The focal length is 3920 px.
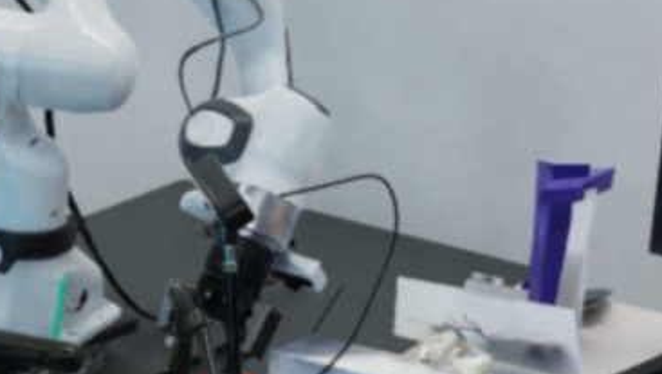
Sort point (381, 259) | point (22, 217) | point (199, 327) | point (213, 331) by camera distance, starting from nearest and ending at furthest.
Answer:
point (199, 327), point (22, 217), point (213, 331), point (381, 259)

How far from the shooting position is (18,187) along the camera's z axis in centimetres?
459.4

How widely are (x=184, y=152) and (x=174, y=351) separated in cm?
23.6

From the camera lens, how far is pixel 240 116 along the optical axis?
453.1 centimetres

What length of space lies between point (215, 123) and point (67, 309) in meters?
0.314

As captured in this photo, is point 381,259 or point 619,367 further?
point 381,259

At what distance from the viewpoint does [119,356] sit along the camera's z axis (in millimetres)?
4784

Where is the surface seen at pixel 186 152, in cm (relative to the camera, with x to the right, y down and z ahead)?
(-16.8, -4.0, 455.9)

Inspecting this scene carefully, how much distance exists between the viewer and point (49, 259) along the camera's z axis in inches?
182.54

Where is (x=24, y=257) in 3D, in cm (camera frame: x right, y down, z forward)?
(-36.1, 8.3, 461.6)

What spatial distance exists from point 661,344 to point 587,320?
107 mm

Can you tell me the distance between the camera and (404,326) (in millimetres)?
4503

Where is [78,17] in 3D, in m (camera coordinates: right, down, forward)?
(-0.293, -0.197, 4.566)

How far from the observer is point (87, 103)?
14.969 feet

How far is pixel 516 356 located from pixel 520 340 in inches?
0.78

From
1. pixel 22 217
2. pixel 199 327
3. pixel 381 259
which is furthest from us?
pixel 381 259

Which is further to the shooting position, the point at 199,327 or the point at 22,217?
the point at 22,217

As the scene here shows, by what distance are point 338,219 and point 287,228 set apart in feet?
3.166

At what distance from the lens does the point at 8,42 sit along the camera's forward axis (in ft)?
14.952

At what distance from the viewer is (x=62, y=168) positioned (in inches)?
181.76

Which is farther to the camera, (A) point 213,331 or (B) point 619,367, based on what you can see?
(A) point 213,331

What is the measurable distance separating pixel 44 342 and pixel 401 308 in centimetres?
42.2

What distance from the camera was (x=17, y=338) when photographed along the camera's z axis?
458.5 centimetres
